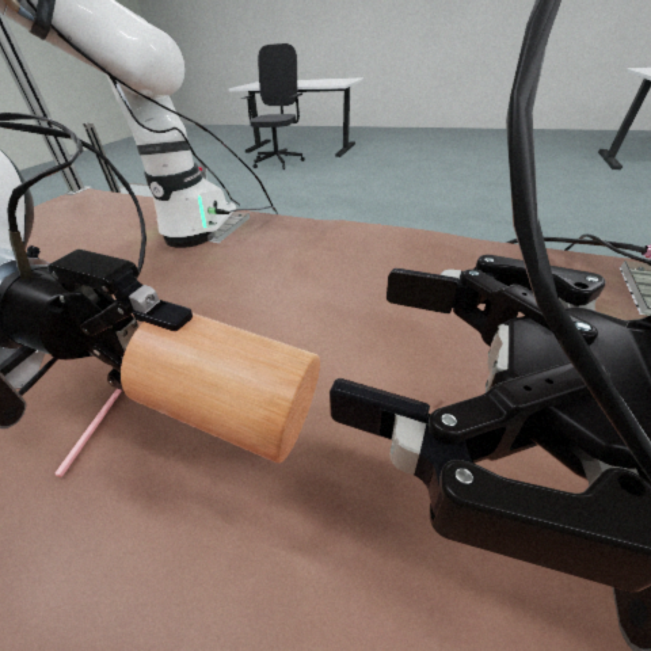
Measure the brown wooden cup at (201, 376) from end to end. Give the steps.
Real span ~ 13.7 cm
Edge pixels: (124, 351), (307, 412)
Apparent span = sqrt((307 - 124)**2 + (412 - 351)**2) = 193 px
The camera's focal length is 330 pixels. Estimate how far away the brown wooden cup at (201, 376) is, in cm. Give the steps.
Distance = focal length * real span / apparent span = 330 * 13.7 / 193 = 23.4 cm
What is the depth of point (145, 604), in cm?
30.2
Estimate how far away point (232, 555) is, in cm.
32.7
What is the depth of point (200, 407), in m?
0.221
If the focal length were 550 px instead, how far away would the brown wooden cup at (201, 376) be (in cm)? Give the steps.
Distance = focal length * real span / apparent span = 550 * 13.7 / 193 = 39.0 cm
